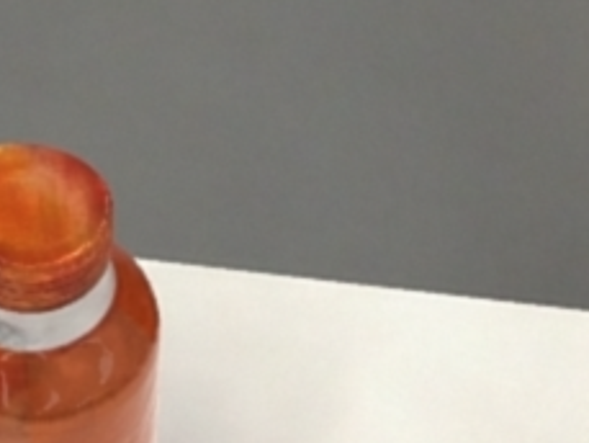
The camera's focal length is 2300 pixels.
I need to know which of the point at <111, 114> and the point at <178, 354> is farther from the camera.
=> The point at <111, 114>, I'd say.
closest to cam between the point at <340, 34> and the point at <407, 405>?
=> Looks like the point at <407, 405>.
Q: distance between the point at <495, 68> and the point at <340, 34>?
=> About 0.13 m.
